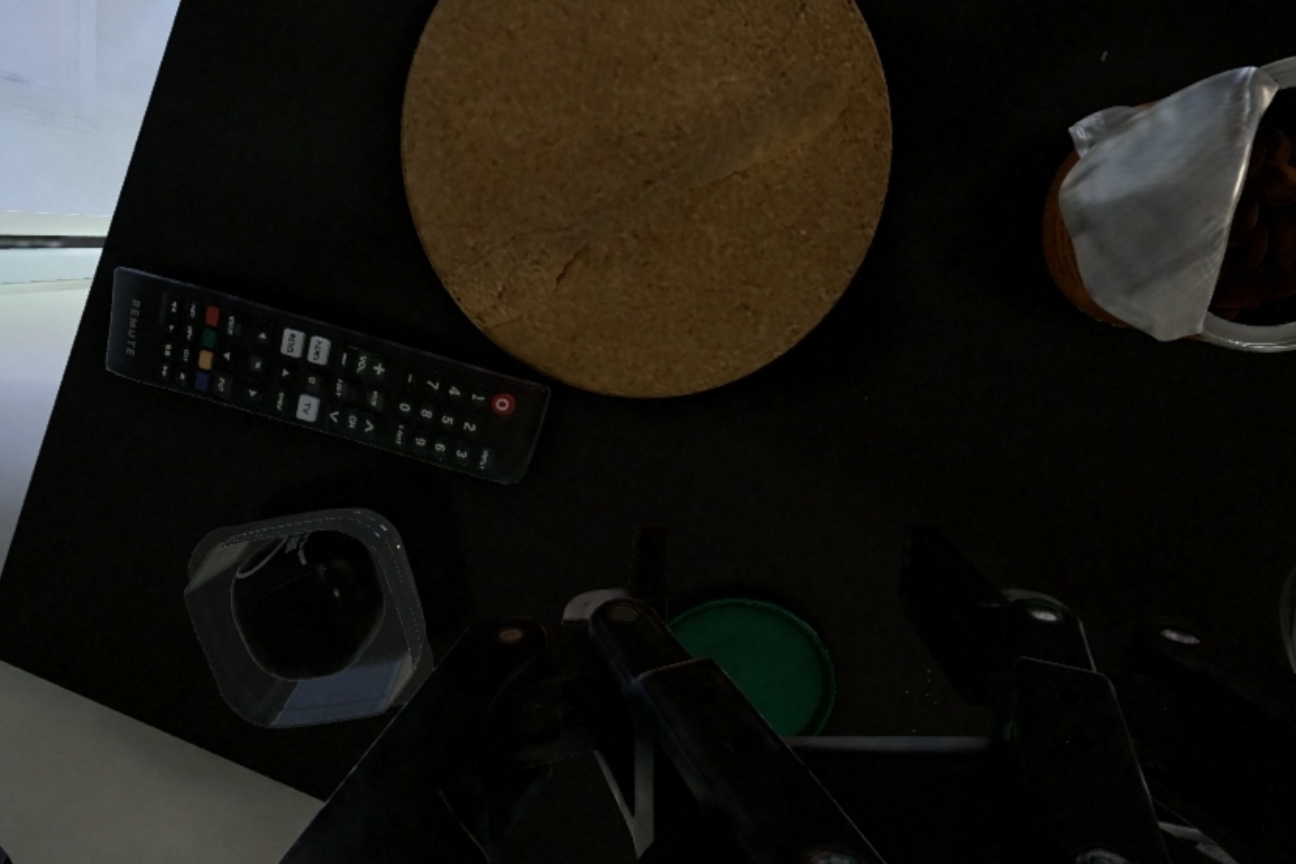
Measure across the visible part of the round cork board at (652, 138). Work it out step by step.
Actual span ~ 18.2 cm
Edges: (400, 138), (892, 138)
Span in pixels = 892 - 400 = 492 px
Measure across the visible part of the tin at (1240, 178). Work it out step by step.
Actual span ~ 8.8 cm
Edges: (1218, 74), (1278, 352)
Span in pixels = sqrt((1278 - 1218)**2 + (352 - 74)**2) = 284 px
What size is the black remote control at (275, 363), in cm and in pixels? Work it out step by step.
Actual span ~ 17.1 cm
Edges: (110, 317), (538, 437)
Span in pixels = sqrt((538 - 110)**2 + (437 - 317)**2) = 445 px
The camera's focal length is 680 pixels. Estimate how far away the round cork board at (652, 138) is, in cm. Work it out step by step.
Distance = focal length * actual span / span in pixels = 680 * 18.2 / 492 = 25.2 cm
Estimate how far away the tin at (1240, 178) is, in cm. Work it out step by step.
Distance = focal length * actual span / span in pixels = 680 * 8.8 / 284 = 21.1 cm
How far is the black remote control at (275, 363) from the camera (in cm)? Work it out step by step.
Distance = focal length * actual span / span in pixels = 680 * 17.1 / 445 = 26.1 cm
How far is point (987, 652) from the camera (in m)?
0.124
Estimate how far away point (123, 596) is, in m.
0.310
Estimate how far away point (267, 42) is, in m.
0.257
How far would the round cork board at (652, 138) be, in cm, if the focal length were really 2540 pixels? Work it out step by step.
Distance = focal length * actual span / span in pixels = 2540 * 18.2 / 492 = 94.0 cm
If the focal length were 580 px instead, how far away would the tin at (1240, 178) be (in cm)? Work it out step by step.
Distance = focal length * actual span / span in pixels = 580 * 8.8 / 284 = 18.0 cm
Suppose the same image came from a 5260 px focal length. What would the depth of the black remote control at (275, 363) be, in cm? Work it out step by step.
Distance = focal length * actual span / span in pixels = 5260 * 17.1 / 445 = 202.1 cm
